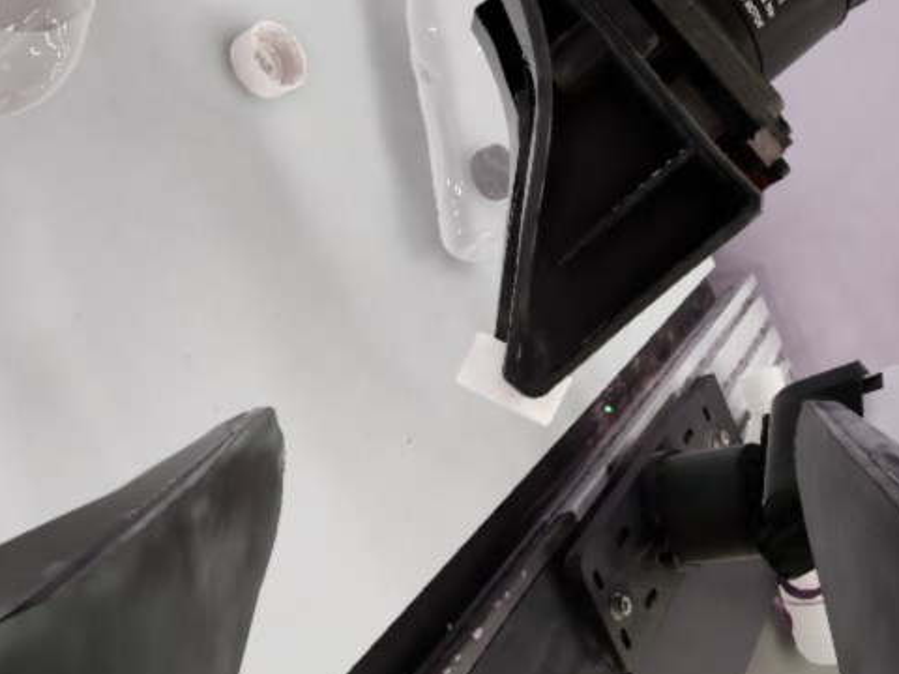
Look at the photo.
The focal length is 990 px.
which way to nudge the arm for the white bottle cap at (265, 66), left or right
left
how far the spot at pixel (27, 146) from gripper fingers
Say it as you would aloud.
two hundred sixty-two millimetres
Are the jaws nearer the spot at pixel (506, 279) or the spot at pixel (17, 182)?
the spot at pixel (506, 279)
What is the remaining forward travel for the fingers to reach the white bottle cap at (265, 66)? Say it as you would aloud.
two hundred sixty-nine millimetres
